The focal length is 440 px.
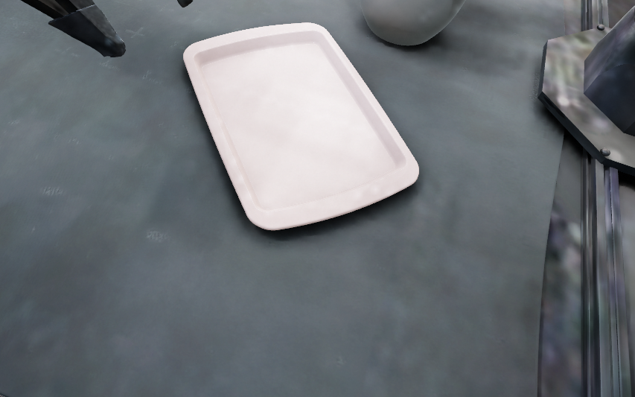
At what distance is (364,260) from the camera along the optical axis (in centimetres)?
32.5

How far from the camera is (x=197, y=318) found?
11.48 inches

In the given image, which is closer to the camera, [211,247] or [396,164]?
[211,247]

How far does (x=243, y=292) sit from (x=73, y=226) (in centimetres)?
13.1

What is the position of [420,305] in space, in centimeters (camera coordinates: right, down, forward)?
(7.3, 7.5, 31.0)

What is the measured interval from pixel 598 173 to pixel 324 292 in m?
0.257

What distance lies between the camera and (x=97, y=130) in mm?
366

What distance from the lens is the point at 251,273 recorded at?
311mm

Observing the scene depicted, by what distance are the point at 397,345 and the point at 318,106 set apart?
0.218m

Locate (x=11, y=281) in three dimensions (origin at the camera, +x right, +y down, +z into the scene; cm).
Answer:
(-19.8, 5.4, 29.4)

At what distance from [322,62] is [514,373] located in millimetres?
316

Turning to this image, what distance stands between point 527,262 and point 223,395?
0.773 feet

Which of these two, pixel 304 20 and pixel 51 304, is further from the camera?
pixel 304 20

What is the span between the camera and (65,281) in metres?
0.297

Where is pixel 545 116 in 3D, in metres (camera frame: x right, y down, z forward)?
(0.225, -0.081, 0.426)

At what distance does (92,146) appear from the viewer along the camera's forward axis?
35.7 cm

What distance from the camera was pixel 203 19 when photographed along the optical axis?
457 mm

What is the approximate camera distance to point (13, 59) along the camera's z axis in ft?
1.315

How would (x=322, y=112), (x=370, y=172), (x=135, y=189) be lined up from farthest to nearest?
(x=322, y=112) > (x=370, y=172) > (x=135, y=189)

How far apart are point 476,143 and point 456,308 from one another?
163mm

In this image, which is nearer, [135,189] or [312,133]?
[135,189]

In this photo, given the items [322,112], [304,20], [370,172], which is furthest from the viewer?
[304,20]

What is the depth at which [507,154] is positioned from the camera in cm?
39.5
